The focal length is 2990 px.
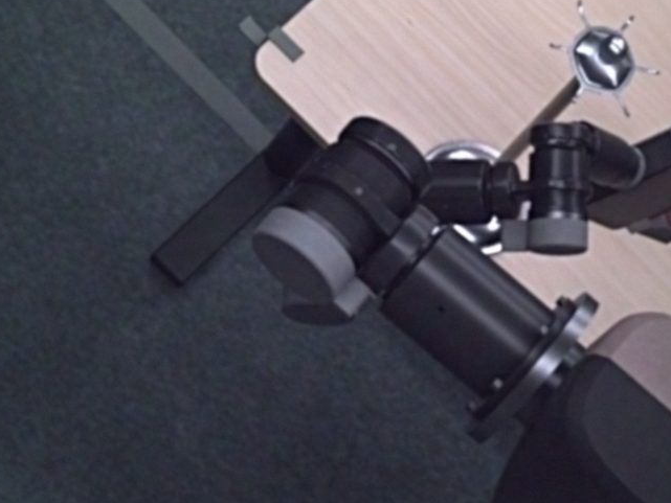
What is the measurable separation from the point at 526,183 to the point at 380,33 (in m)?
0.724

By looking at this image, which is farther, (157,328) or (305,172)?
(157,328)

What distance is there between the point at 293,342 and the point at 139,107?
0.396 meters

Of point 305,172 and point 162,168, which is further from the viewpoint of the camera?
point 162,168

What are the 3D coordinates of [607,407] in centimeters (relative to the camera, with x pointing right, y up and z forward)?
(23.4, -13.4, 256.8)

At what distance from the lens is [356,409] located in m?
4.128

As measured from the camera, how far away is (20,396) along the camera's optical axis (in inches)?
156.48

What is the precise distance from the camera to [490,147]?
11.646 ft

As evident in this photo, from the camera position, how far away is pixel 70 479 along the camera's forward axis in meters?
3.956

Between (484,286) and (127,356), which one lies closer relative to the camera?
(484,286)

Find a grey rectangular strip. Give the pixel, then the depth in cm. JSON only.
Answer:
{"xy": [254, 33], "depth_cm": 354.0}

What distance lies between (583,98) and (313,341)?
692 mm

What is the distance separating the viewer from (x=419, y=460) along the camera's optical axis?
4.132 m

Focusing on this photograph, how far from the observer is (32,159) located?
410.5 cm

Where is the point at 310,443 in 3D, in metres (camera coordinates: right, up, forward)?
(-0.034, -0.263, 4.087)

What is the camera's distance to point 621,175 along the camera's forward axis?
298.1 cm

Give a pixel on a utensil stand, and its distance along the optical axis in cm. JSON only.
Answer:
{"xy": [607, 48], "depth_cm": 313.5}

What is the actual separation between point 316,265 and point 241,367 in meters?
1.504

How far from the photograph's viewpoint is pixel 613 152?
295.0 cm
